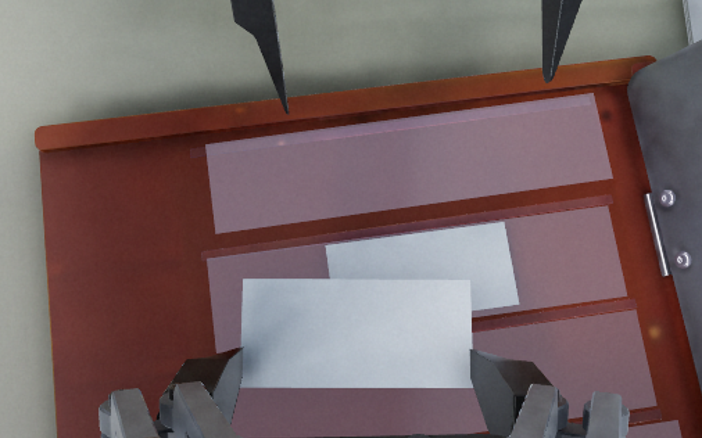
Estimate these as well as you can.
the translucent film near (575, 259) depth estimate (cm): 29
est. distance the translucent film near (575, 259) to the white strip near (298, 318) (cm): 13
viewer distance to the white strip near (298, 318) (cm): 23
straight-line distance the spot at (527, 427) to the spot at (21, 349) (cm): 24
